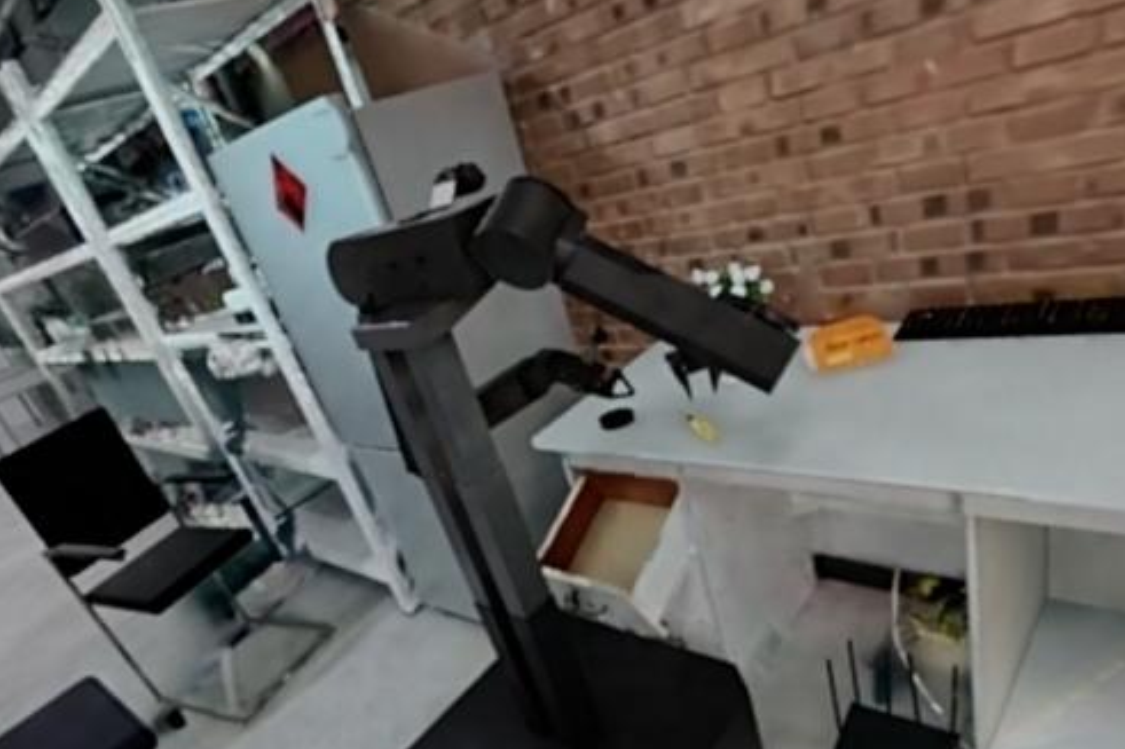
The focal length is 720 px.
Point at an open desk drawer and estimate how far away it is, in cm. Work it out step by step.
Location: (587, 557)
Edges: (595, 617), (637, 474)
Apparent size = √((637 - 595)² + (617 - 474)²) = 149 px
Real size ≈ 32.8 cm
Distance from the camera = focal length · real size / apparent size = 720 · 32.8 / 149 = 158.5 cm
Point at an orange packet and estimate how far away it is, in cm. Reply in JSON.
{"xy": [848, 340], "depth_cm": 143.4}
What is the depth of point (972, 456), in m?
1.073
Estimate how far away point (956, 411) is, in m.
1.196
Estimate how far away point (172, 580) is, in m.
2.214
